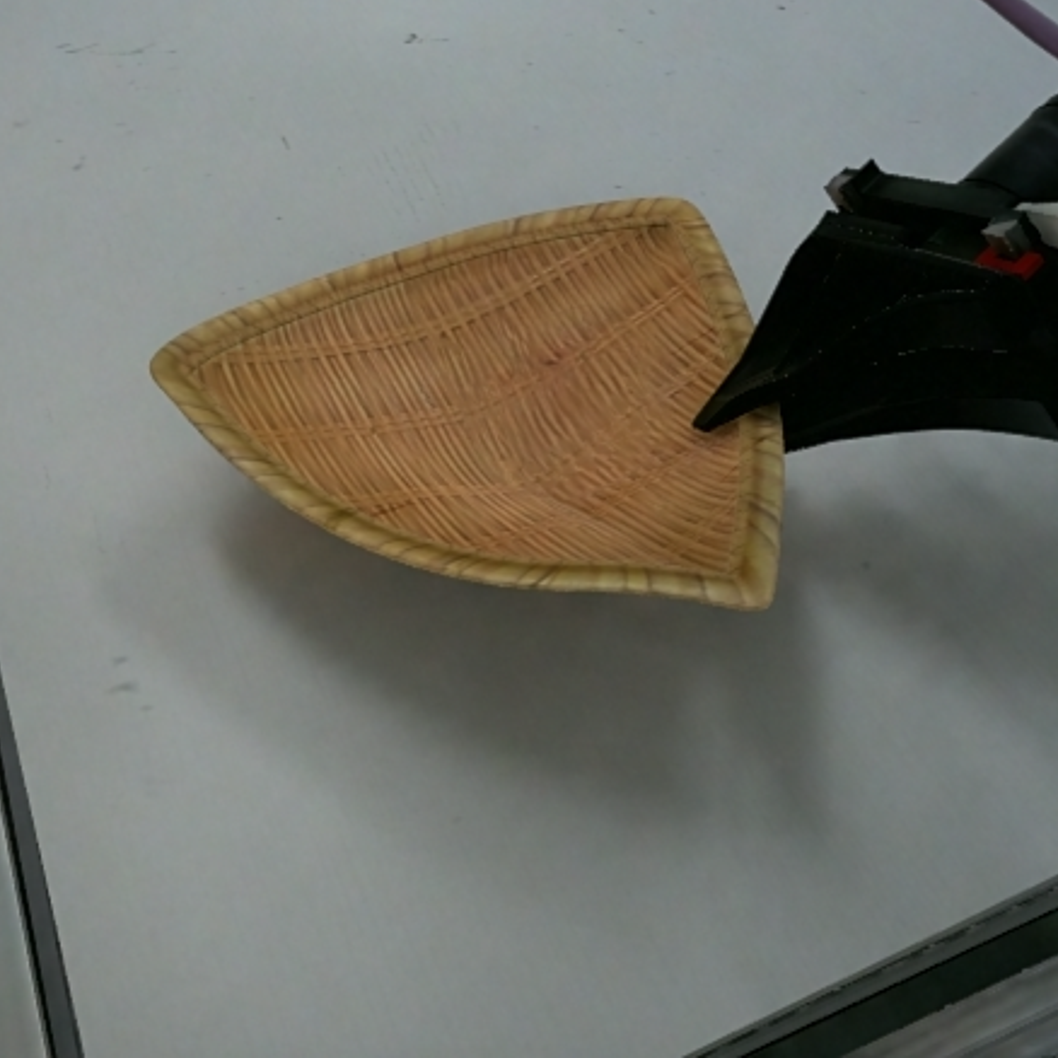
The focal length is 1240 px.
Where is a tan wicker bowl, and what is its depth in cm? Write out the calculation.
Pixel: (535, 421)
Opposite edges: (160, 349), (780, 410)
Span in the image = sqrt((780 - 160)^2 + (410 - 349)^2) = 623 px
Actual span: about 21.7 cm
Distance from the camera = focal length * actual span / span in the image = 1240 * 21.7 / 623 = 43.2 cm
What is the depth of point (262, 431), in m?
0.430
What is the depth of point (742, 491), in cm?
38.6
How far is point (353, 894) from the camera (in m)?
0.378
